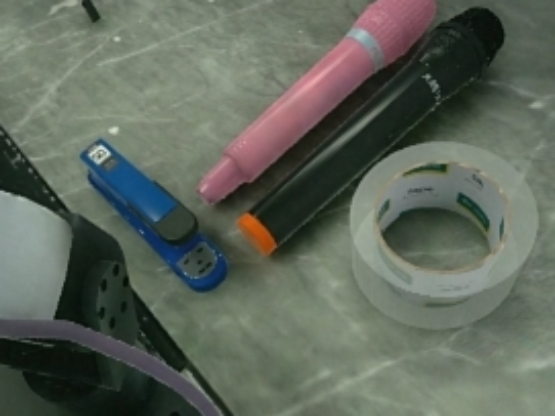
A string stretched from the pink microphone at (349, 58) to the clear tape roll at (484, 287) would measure 21 centimeters.
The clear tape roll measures 11 centimeters across.
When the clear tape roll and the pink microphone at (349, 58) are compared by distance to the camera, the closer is the clear tape roll.
